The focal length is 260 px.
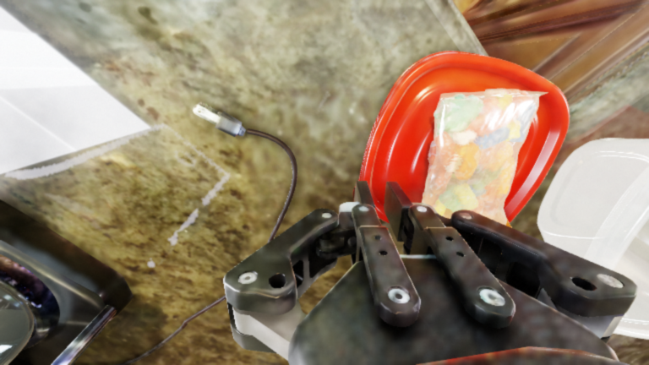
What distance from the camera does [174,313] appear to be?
12.02 inches

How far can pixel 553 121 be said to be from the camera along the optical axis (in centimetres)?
21.0

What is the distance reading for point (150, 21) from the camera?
7.39 inches

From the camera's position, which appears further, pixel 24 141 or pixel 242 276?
pixel 24 141

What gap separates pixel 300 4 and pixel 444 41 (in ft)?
0.36

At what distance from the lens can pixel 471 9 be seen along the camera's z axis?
2.649 feet

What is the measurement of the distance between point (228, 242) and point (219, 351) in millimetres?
174

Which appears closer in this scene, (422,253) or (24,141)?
(422,253)

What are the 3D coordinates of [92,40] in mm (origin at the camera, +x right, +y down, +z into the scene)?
(-175, -107, 193)

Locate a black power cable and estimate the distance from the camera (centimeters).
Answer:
(230, 127), 20.5 centimeters

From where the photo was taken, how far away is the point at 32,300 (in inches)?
9.05

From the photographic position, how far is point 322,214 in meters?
0.12

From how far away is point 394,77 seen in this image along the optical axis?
20.2 cm

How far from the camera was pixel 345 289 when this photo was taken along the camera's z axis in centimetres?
8.0

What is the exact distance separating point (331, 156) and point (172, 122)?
138 millimetres

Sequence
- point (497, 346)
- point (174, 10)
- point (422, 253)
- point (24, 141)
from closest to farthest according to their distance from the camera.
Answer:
point (497, 346) < point (422, 253) < point (174, 10) < point (24, 141)

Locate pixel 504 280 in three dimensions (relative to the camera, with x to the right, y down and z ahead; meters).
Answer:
(0.074, 0.040, 0.106)

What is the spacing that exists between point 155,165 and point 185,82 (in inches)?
3.21
